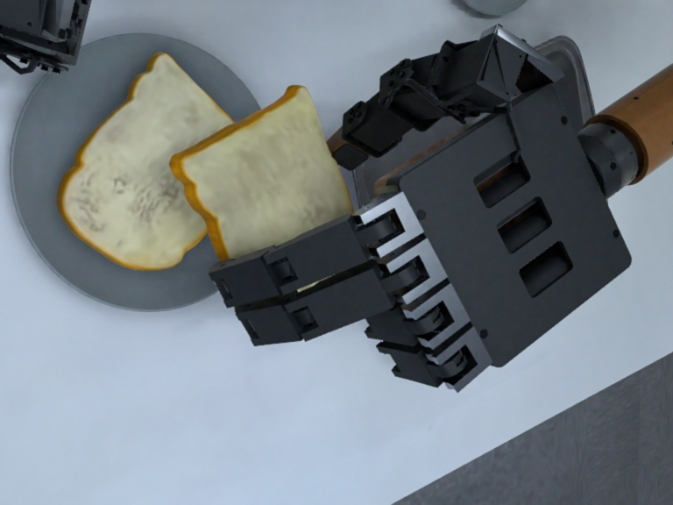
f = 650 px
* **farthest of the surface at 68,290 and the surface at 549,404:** The surface at 549,404
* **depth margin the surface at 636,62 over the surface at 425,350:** 52.4 cm
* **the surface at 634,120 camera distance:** 39.6 cm
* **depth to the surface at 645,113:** 39.9 cm
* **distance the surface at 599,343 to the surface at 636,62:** 38.9 cm
